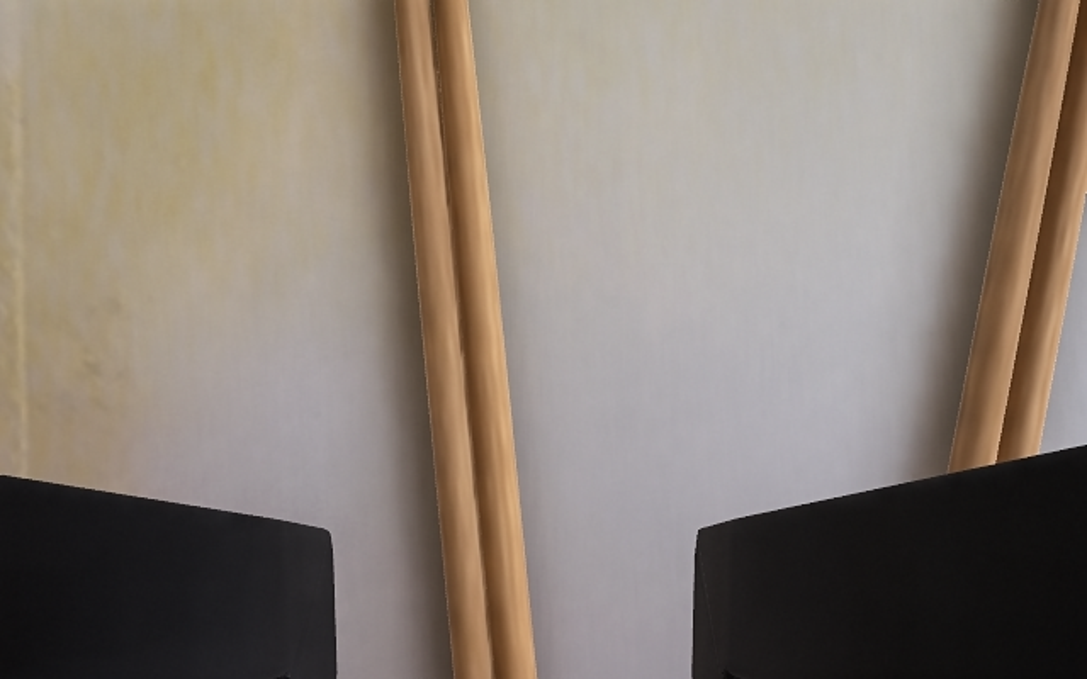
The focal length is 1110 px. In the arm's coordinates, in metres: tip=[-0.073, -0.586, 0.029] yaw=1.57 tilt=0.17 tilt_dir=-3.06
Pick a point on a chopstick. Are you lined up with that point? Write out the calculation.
Chopstick: at (489, 353)
Going straight down, the gripper lands at: (537, 471)
Gap right in the picture ~ -0.007 m
Gap up in the picture ~ 0.020 m
Picture right, in the arm's axes = (cos(yaw), sin(yaw)) = (cos(1.57), sin(1.57)) = (0.001, 1.000)
Picture up, in the arm's axes = (-sin(yaw), cos(yaw)) = (-1.000, 0.001)
Move = gap right * picture right + gap up * picture up = -0.007 * (0.001, 1.000) + 0.020 * (-1.000, 0.001) = (-0.020, -0.007) m
Target = tip + move = (-0.073, -0.586) + (-0.020, -0.007) = (-0.093, -0.593) m
Length of the move = sqrt((-0.020)**2 + (-0.007)**2) = 0.021 m
Lined up (within 0.02 m)? 0.021 >= 0.02, so no
